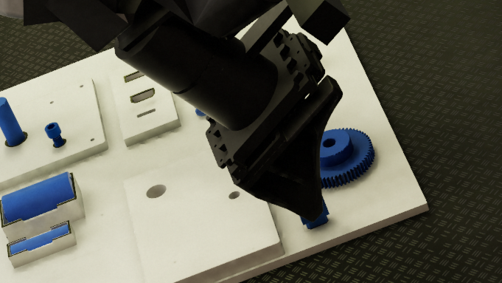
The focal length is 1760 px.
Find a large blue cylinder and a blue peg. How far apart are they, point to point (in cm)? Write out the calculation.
Large blue cylinder: pixel (48, 199), depth ~ 142.5 cm
Blue peg: pixel (15, 131), depth ~ 153.4 cm
Offset across the image ~ 6.6 cm
Depth offset = 153.4 - 142.5 = 10.9 cm
Straight-line distance = sqrt(offset across the image**2 + depth offset**2) = sqrt(6.6**2 + 10.9**2) = 12.7 cm
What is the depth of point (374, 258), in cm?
128.7
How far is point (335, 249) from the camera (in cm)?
130.9
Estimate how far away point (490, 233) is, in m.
1.27
